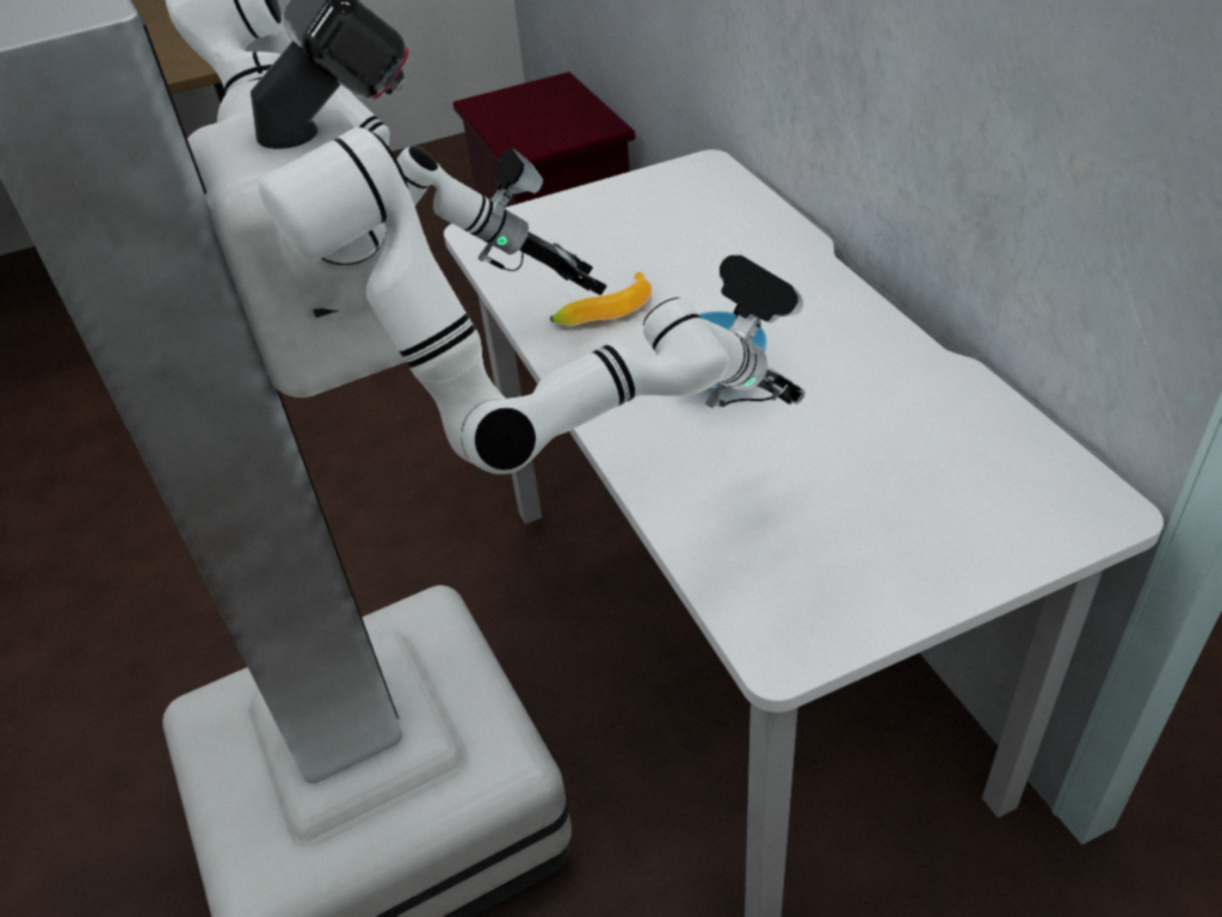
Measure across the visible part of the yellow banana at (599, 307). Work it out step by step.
Actual size ≈ 16.3 cm
Edges: (563, 324), (651, 284)
Size in the image = √((651 − 563)² + (324 − 284)²) = 97 px
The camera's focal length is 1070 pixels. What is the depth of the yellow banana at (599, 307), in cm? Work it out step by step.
Distance = focal length × actual size / size in the image = 1070 × 16.3 / 97 = 179.8 cm
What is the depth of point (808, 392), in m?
1.589
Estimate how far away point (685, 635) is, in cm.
221.0
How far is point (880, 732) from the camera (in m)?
2.012
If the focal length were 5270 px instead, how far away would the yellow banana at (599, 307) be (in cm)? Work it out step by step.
Distance = focal length × actual size / size in the image = 5270 × 16.3 / 97 = 885.6 cm
